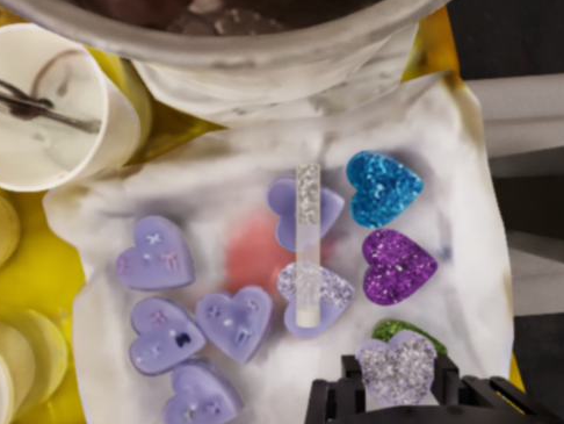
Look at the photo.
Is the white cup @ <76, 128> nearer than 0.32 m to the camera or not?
yes
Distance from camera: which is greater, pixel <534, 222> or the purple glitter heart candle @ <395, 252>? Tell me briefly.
Pixel <534, 222> sits farther back.
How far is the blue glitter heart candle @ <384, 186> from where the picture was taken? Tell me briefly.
It's 0.207 m away.
